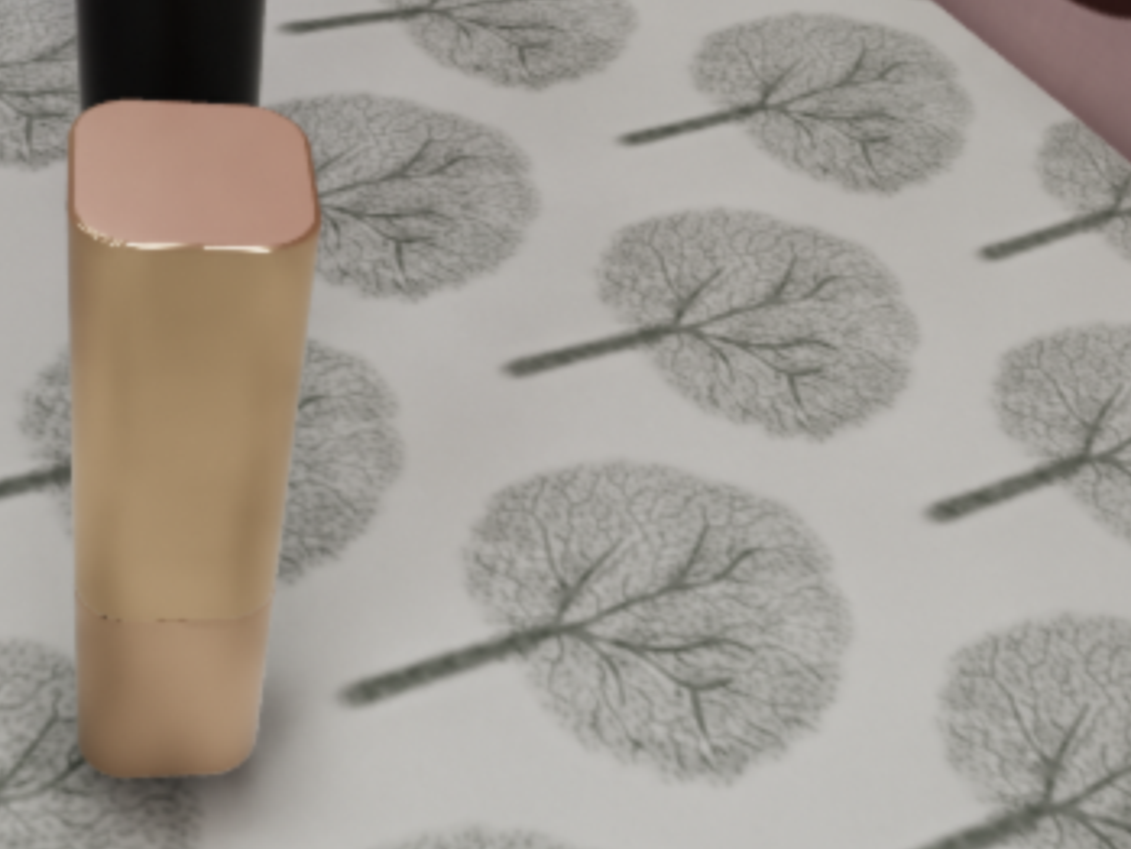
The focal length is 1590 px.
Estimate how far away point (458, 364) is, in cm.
22.7
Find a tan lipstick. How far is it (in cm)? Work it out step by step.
Pixel: (147, 724)
Endpoints: (74, 683), (261, 683)
Size in pixels = 261 - 74 = 187 px
Physical size ≈ 1.9 cm
Distance = focal length × physical size / size in pixels = 1590 × 1.9 / 187 = 16.2 cm
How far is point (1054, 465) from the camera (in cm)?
22.9
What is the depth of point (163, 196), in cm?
12.4
